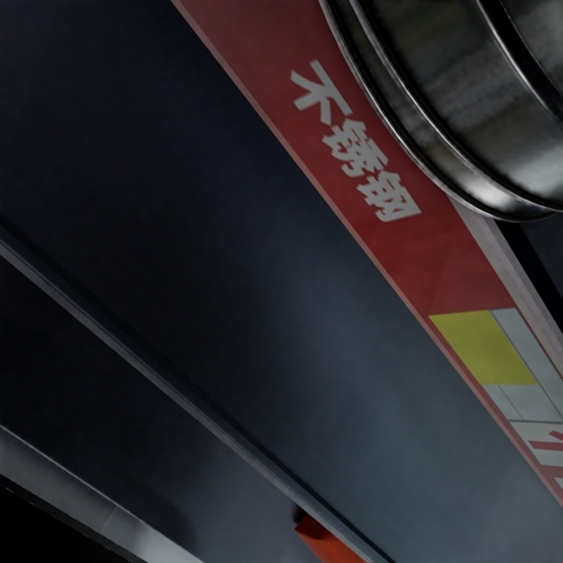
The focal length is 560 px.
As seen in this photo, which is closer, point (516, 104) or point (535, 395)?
point (516, 104)

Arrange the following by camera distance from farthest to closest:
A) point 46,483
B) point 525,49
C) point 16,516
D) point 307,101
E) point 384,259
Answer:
1. point 46,483
2. point 16,516
3. point 384,259
4. point 307,101
5. point 525,49

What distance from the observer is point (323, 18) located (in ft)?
0.408

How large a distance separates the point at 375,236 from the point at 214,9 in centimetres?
7.7

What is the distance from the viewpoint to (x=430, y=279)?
0.572 ft

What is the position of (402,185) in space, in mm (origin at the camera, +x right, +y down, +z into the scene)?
(33, -26, 151)

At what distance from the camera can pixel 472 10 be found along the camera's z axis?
0.099 meters

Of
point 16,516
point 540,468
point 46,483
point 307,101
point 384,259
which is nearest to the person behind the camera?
point 307,101

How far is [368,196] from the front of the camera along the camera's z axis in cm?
15.9

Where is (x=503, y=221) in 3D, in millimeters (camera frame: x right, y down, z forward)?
(62, -17, 158)

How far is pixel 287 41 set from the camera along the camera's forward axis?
133mm

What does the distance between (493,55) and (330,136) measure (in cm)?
5.2

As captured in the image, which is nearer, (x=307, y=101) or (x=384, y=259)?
(x=307, y=101)

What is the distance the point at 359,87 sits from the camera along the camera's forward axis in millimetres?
134

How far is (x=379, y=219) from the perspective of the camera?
164 mm

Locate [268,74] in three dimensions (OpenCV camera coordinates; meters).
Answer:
(-0.003, -0.053, 0.142)

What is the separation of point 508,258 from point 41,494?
0.963 metres

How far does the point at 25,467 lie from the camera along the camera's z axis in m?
0.909

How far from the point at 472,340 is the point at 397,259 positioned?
0.135 ft

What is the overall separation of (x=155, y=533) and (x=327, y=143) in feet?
3.471

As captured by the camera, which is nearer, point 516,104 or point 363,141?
point 516,104

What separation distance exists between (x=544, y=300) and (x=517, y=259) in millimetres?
19

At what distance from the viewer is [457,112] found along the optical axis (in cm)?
11.4
